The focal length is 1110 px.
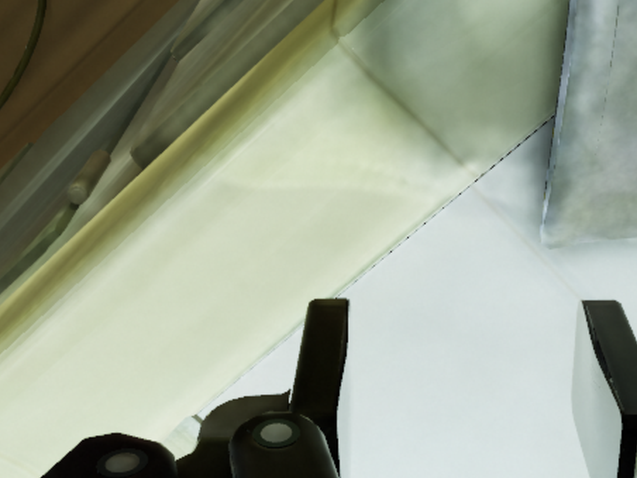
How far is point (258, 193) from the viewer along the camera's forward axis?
0.291 meters

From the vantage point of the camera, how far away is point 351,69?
274 millimetres

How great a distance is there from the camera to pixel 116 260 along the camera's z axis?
30.1 centimetres

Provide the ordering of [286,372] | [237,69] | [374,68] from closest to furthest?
1. [374,68]
2. [286,372]
3. [237,69]

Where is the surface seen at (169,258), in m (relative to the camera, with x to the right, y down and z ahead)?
(-0.039, 0.005, 0.299)

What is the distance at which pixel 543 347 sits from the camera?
0.319 m

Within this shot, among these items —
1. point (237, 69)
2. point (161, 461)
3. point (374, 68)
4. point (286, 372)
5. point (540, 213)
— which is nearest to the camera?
point (161, 461)

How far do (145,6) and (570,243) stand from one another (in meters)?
0.982

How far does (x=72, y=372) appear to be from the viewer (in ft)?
1.042

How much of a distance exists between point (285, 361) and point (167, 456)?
0.187 m

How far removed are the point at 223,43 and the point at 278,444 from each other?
0.974 feet

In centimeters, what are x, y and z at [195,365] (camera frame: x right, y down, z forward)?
(-3.5, 3.6, 32.0)

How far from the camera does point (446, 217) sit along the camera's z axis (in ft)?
0.994

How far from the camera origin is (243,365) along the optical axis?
12.65 inches

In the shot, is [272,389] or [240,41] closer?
[272,389]

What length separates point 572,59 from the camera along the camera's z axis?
0.268m

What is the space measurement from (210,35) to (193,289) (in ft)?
0.630

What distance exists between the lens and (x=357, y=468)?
34.0 cm

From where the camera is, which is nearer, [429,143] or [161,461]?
[161,461]

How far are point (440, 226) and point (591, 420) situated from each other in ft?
0.461

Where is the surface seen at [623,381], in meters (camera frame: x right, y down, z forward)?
(0.043, 0.020, 0.154)

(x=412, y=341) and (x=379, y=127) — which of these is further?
(x=412, y=341)

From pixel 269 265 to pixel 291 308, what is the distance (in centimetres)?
1.5
